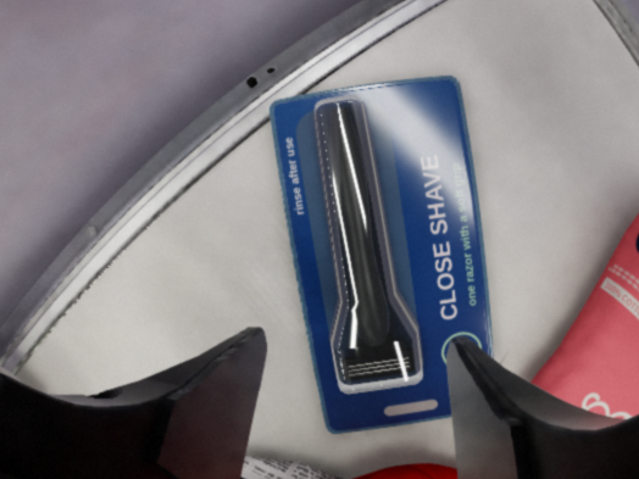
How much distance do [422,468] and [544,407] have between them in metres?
0.158

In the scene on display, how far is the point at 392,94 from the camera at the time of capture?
21.9 cm

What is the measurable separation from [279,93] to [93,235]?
6.73 inches

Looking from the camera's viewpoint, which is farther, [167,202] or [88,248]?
[88,248]

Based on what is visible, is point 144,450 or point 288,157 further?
point 288,157

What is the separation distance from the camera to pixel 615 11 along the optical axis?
0.744 feet

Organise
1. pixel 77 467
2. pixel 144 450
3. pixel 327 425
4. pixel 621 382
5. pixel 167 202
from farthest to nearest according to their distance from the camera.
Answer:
pixel 167 202 → pixel 327 425 → pixel 621 382 → pixel 144 450 → pixel 77 467

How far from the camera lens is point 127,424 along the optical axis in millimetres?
68

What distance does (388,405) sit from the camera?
0.234m

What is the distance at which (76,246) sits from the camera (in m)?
0.295

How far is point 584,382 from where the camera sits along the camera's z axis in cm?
18.6

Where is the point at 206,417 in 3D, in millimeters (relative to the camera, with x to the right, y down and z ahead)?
(-29, 44, 98)

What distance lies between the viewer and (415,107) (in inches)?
8.60

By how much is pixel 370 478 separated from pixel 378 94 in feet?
0.695

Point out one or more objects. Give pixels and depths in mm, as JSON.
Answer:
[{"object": "blue flat package", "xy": [368, 199], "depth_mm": 205}]

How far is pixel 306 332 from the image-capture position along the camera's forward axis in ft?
0.773

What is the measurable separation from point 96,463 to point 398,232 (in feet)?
0.624

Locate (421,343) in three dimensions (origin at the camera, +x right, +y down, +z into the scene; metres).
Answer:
(0.057, 0.058, 0.229)
